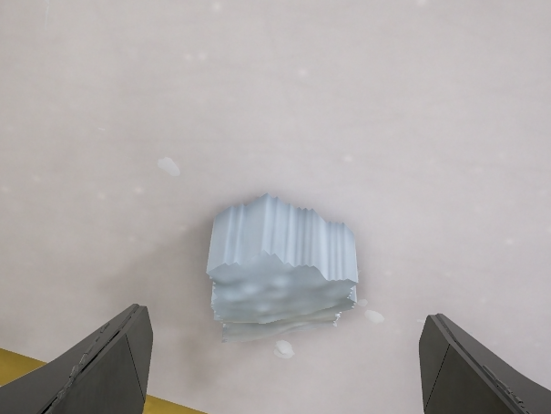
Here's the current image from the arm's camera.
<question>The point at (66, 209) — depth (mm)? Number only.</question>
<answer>161</answer>
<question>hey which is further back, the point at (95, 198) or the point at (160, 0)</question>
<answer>point at (95, 198)</answer>
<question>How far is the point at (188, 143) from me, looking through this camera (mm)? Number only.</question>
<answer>150</answer>
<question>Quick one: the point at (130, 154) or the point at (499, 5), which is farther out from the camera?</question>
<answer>point at (130, 154)</answer>
